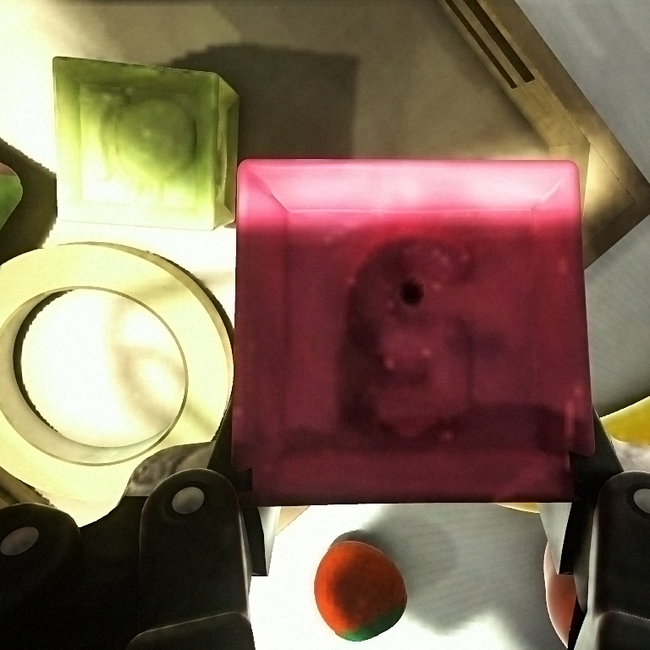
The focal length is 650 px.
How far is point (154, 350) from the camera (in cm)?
29.3
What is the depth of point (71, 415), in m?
0.297
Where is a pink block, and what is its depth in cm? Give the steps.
Position in the image: (445, 365)
Opposite edges: (234, 333), (587, 333)
Size in the image = 587 - 234 = 353 px
Physical size: about 5.2 cm
Depth = focal length * physical size / size in the image = 650 * 5.2 / 353 = 9.6 cm
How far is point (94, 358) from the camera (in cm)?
29.2
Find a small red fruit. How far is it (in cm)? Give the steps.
Position in the image: (367, 603)
Opposite edges: (323, 556), (392, 626)
Size in the image = sqrt((392 - 323)^2 + (626 - 556)^2) = 98 px
Physical size: about 4.4 cm
Depth = focal length * physical size / size in the image = 650 * 4.4 / 98 = 29.2 cm
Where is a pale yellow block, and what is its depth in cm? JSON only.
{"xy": [170, 127], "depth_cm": 22.4}
